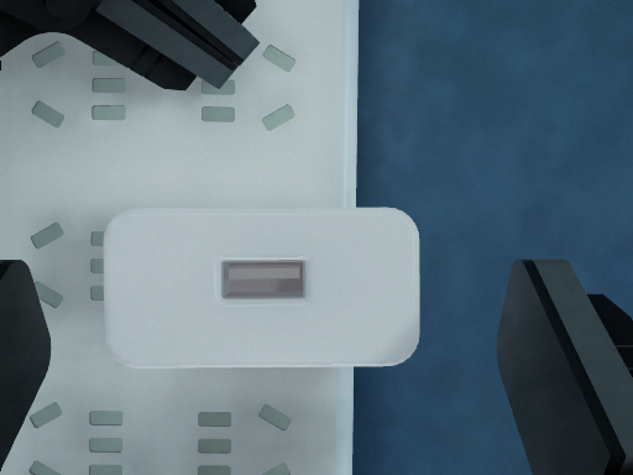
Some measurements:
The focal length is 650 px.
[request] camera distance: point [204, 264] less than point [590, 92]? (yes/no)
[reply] yes
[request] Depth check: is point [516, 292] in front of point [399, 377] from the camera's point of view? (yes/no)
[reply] yes
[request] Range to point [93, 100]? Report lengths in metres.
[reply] about 0.154 metres
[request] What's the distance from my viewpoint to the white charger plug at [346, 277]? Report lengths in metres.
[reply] about 0.103 metres
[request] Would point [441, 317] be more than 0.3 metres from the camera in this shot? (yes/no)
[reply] no
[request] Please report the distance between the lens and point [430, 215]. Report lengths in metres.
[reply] about 0.185 metres
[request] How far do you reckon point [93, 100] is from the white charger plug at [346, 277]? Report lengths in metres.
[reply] about 0.086 metres
